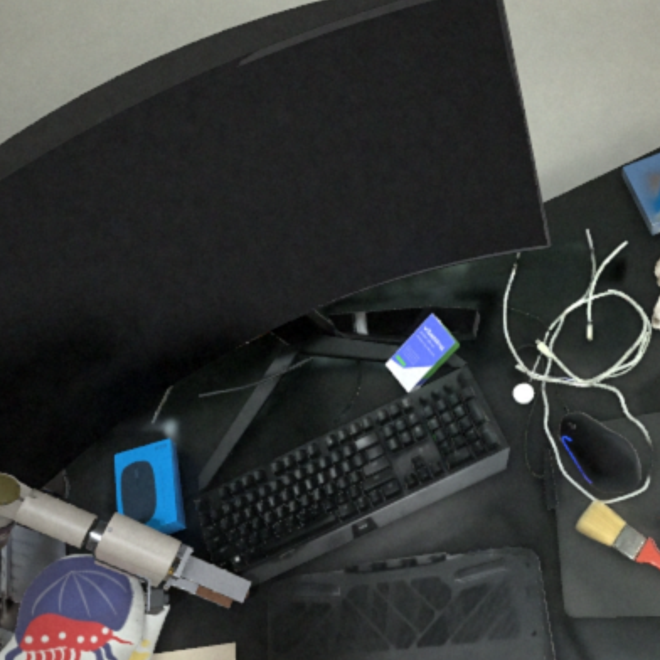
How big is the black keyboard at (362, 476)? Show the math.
Real size: about 43.3 cm
Edges: (207, 553), (491, 414)
Size in the image = sqrt((491 - 207)^2 + (553 - 414)^2) = 316 px
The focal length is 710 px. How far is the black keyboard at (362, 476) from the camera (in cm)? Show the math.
Depth = focal length * real size / size in the image = 710 * 43.3 / 316 = 97.3 cm
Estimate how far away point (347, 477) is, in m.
0.966
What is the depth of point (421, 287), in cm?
108.8
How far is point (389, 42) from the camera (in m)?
0.655
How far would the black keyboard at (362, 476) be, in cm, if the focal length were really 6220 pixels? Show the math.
Depth = focal length * real size / size in the image = 6220 * 43.3 / 316 = 852.3 cm
